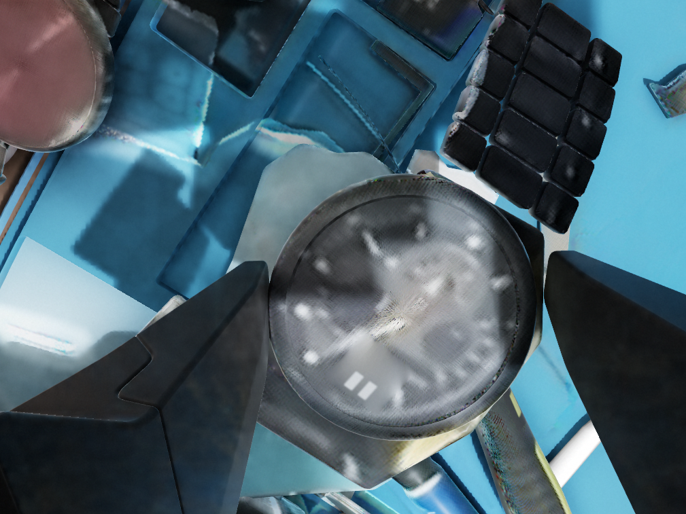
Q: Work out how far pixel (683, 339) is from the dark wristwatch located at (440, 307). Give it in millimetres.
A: 41 millimetres
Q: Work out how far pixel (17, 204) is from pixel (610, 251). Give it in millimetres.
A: 166 millimetres
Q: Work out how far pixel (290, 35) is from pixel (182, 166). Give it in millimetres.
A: 45 millimetres
